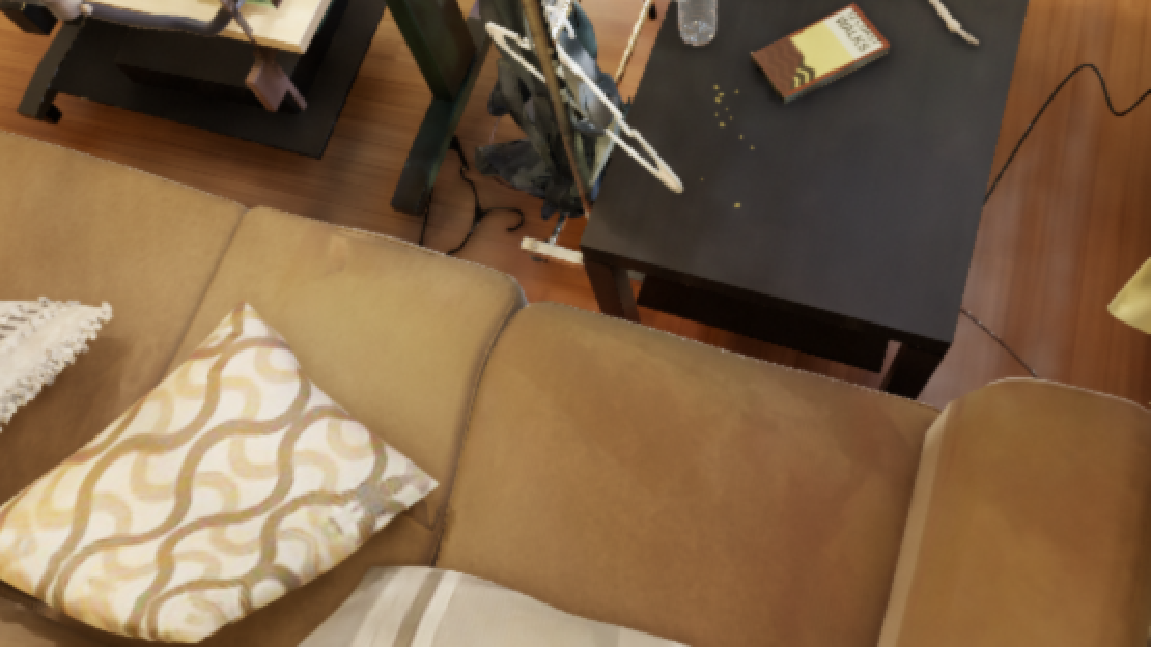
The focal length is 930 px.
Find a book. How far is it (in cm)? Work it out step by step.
Position in the image: (811, 54)
Opposite edges: (765, 80), (872, 26)
Apparent span = √((872 - 765)² + (80 - 26)²) = 120 px
Actual span ≈ 19.2 cm
Depth = focal length × actual span / apparent span = 930 × 19.2 / 120 = 148.8 cm
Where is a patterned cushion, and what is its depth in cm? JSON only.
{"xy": [254, 500], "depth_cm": 128.4}
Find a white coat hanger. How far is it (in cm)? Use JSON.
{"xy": [664, 173], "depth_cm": 127.5}
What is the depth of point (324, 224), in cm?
165.0
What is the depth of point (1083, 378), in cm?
166.6
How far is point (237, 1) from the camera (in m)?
1.435
